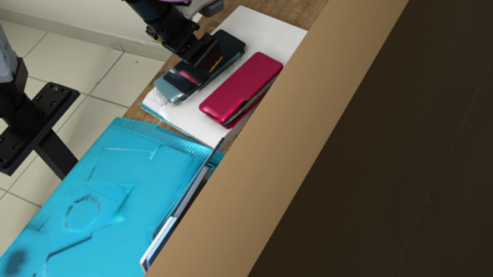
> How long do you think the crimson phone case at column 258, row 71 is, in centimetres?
Probably 15.4 cm.
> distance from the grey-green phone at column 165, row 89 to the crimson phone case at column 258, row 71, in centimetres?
18.0 cm or so.
